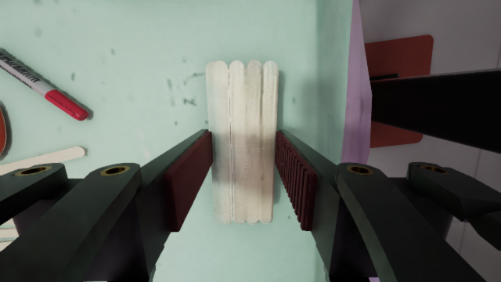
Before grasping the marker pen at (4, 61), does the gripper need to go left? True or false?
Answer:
True.
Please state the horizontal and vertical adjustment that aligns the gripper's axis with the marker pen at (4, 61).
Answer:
It's 0.173 metres to the left and 0.057 metres up in the gripper's frame.
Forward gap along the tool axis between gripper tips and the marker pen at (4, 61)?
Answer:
0.026 metres in the pointing direction.
